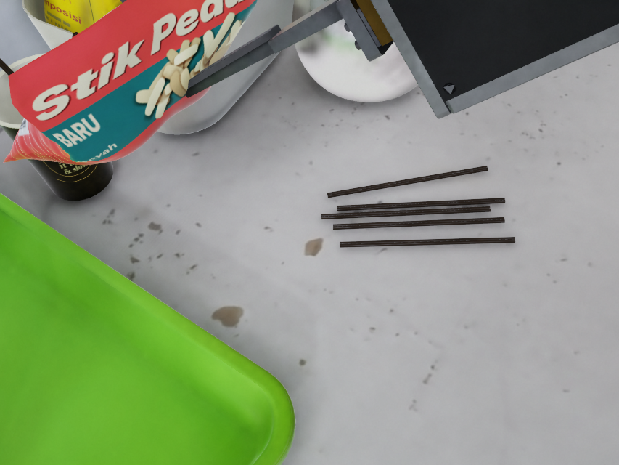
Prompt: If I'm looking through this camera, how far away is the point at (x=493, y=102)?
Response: 57.7 cm

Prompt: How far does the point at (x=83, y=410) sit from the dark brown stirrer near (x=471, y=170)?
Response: 31.7 cm

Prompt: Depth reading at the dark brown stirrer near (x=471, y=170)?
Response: 53.4 cm

